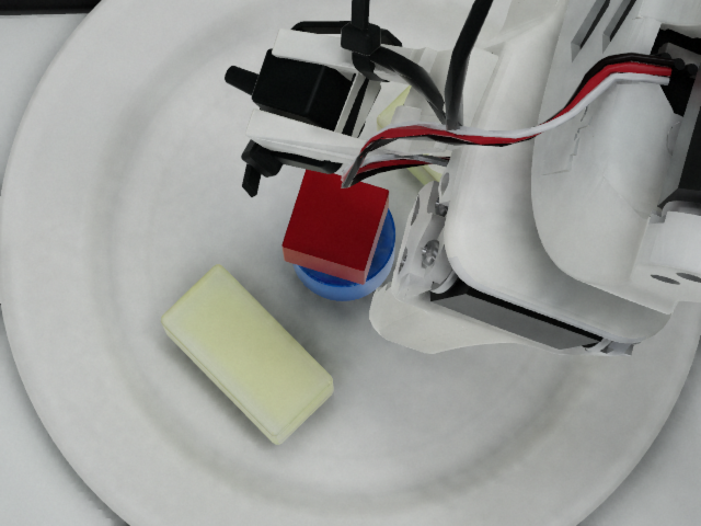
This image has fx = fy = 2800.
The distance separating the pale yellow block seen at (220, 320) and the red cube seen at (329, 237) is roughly 38 mm.
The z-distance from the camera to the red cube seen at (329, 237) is 646 mm.
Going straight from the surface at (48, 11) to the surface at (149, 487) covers 123 mm.
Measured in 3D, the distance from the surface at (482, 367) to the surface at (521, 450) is 23 mm.
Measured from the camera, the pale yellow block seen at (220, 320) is 665 mm away.
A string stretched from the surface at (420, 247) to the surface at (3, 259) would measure 179 mm.
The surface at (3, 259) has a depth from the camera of 677 mm.
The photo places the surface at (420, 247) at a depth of 527 mm.
